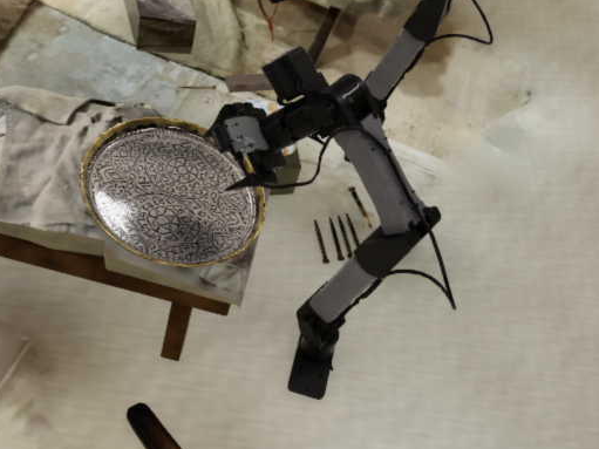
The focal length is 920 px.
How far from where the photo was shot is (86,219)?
4.771 feet

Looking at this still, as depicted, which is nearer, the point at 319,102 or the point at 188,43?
the point at 319,102

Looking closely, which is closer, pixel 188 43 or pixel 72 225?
pixel 72 225

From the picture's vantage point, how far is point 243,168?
138.2cm

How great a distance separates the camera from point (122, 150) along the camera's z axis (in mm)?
1560

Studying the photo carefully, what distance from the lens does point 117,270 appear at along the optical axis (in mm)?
1462

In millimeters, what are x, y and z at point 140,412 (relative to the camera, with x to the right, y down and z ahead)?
(-272, 320, 1574)

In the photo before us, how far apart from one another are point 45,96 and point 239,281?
0.498 m

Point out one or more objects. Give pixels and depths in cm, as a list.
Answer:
- mottled grey box [147,9]: 212.5 cm

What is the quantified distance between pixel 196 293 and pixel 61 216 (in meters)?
0.243

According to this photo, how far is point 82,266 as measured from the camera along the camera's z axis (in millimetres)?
1500

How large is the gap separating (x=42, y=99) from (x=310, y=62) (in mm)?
533

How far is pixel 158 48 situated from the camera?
86.28 inches

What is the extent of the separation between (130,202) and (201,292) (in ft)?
0.622

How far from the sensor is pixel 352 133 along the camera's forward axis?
133.3 centimetres

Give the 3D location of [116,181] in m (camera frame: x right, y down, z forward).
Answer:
(-0.300, -0.071, 1.516)

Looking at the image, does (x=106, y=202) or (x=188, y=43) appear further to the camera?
(x=188, y=43)

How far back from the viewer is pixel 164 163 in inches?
61.93
